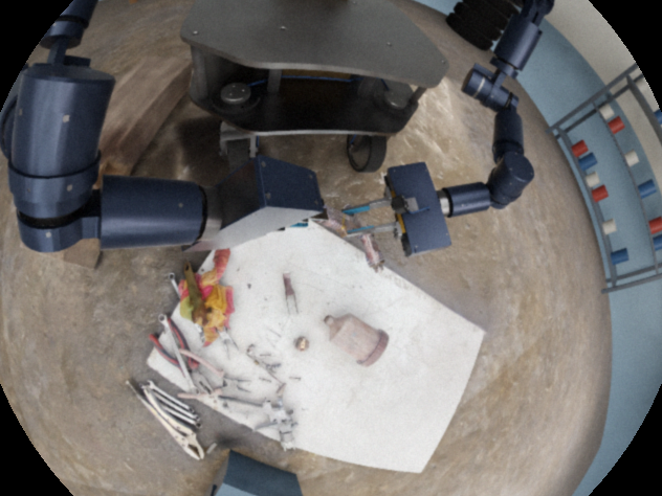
Prompt: How far apart are the spot at pixel x=318, y=117 and the silver spray gun at x=285, y=420 in real space, point to point?
Response: As the crow flies, the spot at pixel x=318, y=117 to the silver spray gun at x=285, y=420 is 64.6 centimeters.

Prompt: How far apart are the spray gun paint cup at x=348, y=341 and the pink handled pliers at x=215, y=369 in real space, point to point?
Response: As the crow flies, the spray gun paint cup at x=348, y=341 to the pink handled pliers at x=215, y=369 is 30.0 centimeters.

Prompt: How far apart are the silver locking pliers at x=150, y=402 and the gold flat wrench at x=197, y=301 in real space, point to point?
Response: As the crow flies, the silver locking pliers at x=150, y=402 to the gold flat wrench at x=197, y=301 is 29.5 centimeters.

Prompt: How far apart are the spot at pixel x=422, y=249 and the spot at pixel x=504, y=229 in real space, point to point?
Response: As the crow flies, the spot at pixel x=422, y=249 to the spot at pixel x=504, y=229 is 76.0 centimeters.

Prompt: How far apart are the spot at pixel x=306, y=270 and the spot at pixel x=147, y=297 in real space, point to point?
Response: As the crow flies, the spot at pixel x=306, y=270 to the spot at pixel x=147, y=297 is 40.4 centimeters.

Prompt: How far apart are the spot at pixel x=449, y=423 and the spot at pixel x=443, y=97 in real space, point to point?
Response: As the crow flies, the spot at pixel x=449, y=423 to the spot at pixel x=443, y=97 is 141.7 centimeters.

Prompt: What is the distance between the camera and the pink handled pliers at x=215, y=369?
Response: The range from the camera to the pink handled pliers at x=215, y=369 is 45.1 centimeters.

